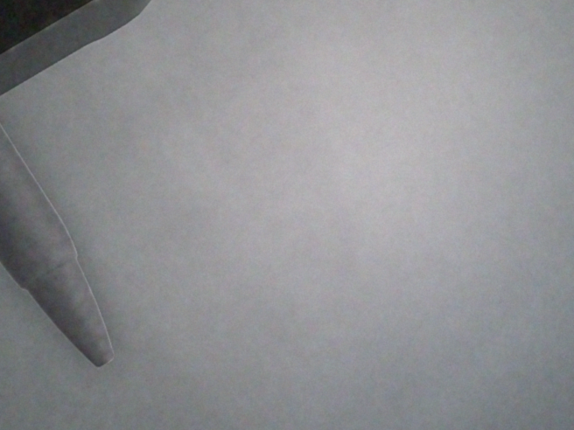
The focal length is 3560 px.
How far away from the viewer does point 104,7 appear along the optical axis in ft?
1.46

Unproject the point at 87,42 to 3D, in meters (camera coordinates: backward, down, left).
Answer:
(-0.462, -0.022, 0.026)

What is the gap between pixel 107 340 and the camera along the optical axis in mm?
562

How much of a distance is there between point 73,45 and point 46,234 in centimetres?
10.4

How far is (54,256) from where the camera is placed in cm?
55.9

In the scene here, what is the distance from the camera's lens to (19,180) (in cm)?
56.0

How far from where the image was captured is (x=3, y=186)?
22.00 inches

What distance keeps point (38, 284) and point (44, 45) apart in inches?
4.68

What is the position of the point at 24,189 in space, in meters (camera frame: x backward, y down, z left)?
(-0.560, -0.004, 0.041)

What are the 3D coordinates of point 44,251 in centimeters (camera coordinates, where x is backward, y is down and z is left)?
(-55.8, 0.6, 3.8)

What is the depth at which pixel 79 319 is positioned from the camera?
0.56 meters

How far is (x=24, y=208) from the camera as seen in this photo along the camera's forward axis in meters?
0.56

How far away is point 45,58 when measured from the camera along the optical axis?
0.46 m

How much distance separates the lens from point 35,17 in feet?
1.43
